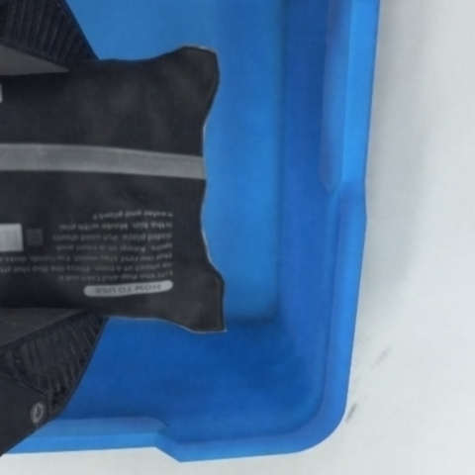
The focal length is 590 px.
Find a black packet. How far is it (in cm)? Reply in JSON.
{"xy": [102, 223], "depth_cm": 15.5}
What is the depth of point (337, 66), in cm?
21.7
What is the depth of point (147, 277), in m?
0.162
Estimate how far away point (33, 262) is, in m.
0.158
